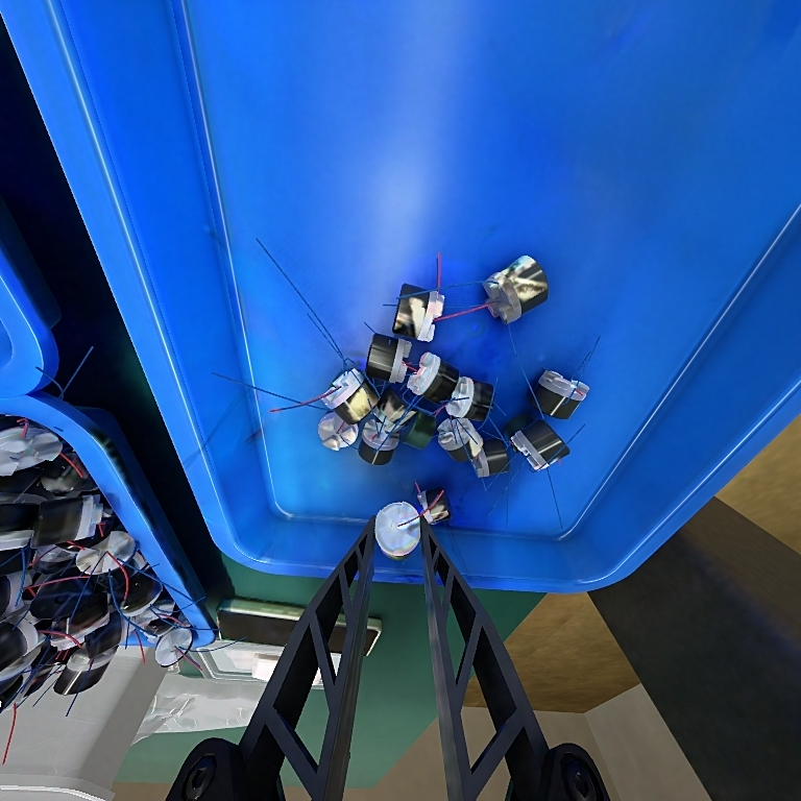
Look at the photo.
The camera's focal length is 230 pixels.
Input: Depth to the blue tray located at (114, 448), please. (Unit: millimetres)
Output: about 110 mm
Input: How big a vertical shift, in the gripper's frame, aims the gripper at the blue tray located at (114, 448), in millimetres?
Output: up: 27 mm
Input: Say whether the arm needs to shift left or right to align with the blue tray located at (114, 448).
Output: left
